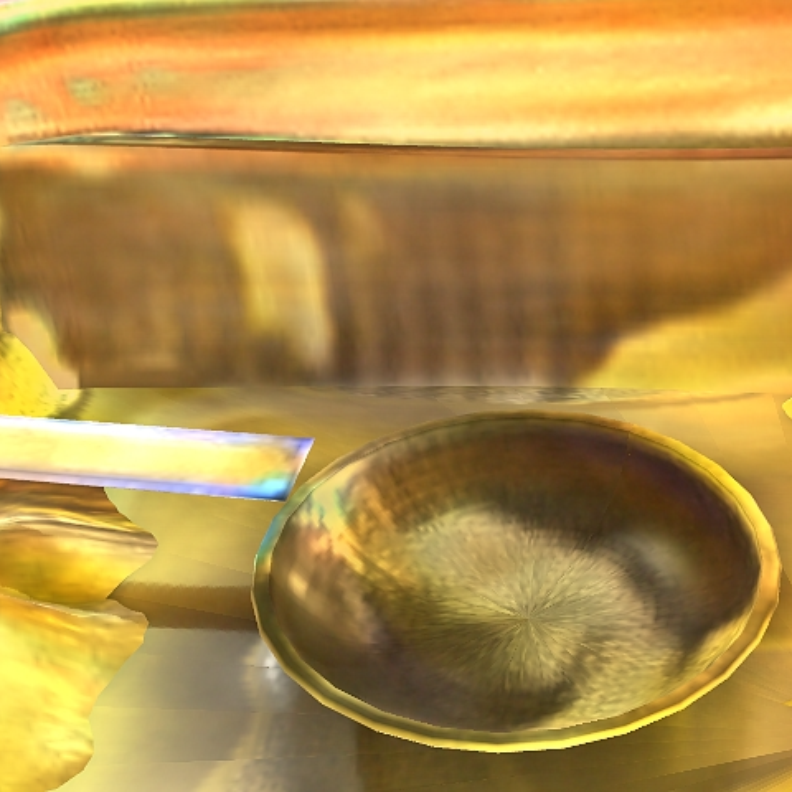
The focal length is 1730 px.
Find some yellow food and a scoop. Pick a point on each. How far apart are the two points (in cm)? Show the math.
Yellow food: pixel (10, 551), depth: about 22.3 cm
Scoop: pixel (588, 545), depth: about 21.8 cm
Gap in the image plane: about 7.4 cm
Depth gap = 22.3 - 21.8 = 0.5 cm
Straight-line distance = sqrt(gap in the image plane^2 + depth gap^2) = sqrt(7.4^2 + 0.5^2) = 7.4 cm
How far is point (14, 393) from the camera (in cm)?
26.1
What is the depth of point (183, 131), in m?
0.259
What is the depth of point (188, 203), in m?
0.256
